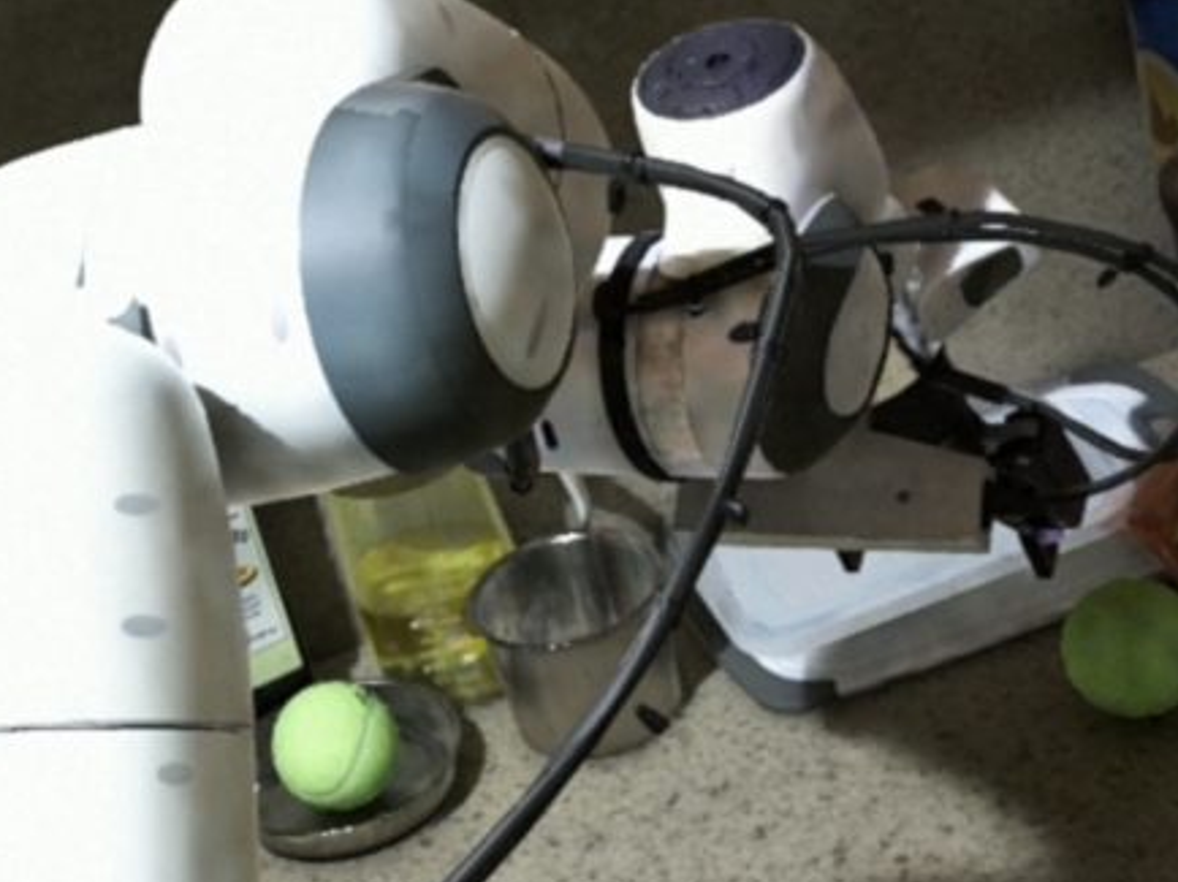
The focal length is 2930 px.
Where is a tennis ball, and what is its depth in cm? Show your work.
Pixel: (1114, 663)
Edge pixels: (1133, 578), (1133, 715)
Size in pixels = 715 − 578 = 137 px
Real size ≈ 6.5 cm
Distance = focal length × real size ÷ size in pixels = 2930 × 6.5 ÷ 137 = 139.0 cm
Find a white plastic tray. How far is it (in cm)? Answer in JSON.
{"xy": [929, 628], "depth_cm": 151.8}
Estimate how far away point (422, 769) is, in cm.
154.4
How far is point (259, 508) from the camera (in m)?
1.628
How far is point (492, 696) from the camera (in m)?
1.585
